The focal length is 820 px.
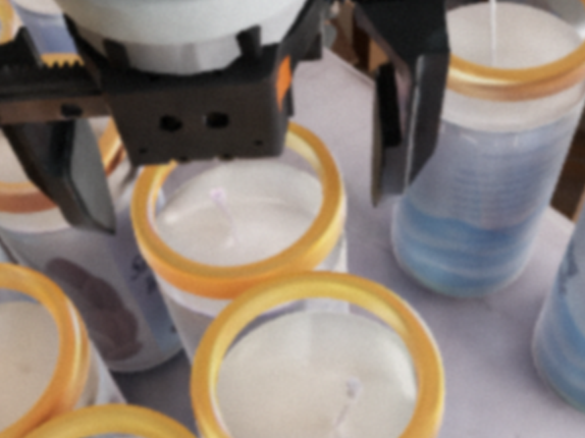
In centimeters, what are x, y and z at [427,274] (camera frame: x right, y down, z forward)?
(6.2, 2.6, 38.9)

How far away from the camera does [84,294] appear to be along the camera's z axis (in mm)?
323

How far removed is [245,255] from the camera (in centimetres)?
27.7

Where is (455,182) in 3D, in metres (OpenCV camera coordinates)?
(0.063, -0.014, 0.329)

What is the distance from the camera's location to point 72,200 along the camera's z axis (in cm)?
22.8

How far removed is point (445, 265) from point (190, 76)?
0.770 feet

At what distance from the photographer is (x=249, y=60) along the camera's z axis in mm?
167

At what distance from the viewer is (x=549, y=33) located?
1.082 feet

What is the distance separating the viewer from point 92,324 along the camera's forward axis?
34.5 centimetres

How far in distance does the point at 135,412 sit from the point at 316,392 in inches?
2.29

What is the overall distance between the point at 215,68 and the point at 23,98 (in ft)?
0.162

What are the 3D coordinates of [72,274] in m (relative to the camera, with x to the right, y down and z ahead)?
(-0.086, 0.021, 0.310)

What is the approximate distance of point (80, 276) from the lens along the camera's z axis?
31.2cm

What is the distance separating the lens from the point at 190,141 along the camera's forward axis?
180 mm

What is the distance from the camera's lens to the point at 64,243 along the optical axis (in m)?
0.294

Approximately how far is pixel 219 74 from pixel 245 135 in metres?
0.017
